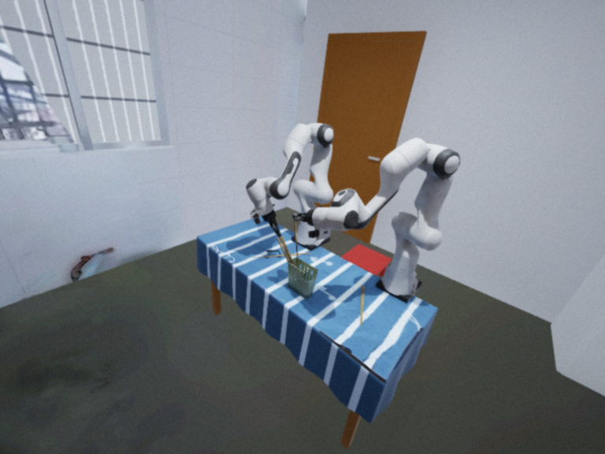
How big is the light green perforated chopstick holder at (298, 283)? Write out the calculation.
Physical size ≈ 14.4 cm
Edges: (288, 268), (314, 284)
Apparent size = √((314 - 288)² + (284 - 268)²) = 31 px
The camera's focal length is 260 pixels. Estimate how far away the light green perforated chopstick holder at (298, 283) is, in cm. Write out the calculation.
Distance from the camera = focal length × physical size / apparent size = 260 × 14.4 / 31 = 120.8 cm
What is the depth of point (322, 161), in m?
1.46
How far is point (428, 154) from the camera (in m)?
1.01
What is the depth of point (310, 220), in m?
1.06
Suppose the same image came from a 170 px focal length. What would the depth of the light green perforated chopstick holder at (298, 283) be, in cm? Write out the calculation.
Distance from the camera = focal length × physical size / apparent size = 170 × 14.4 / 31 = 79.0 cm
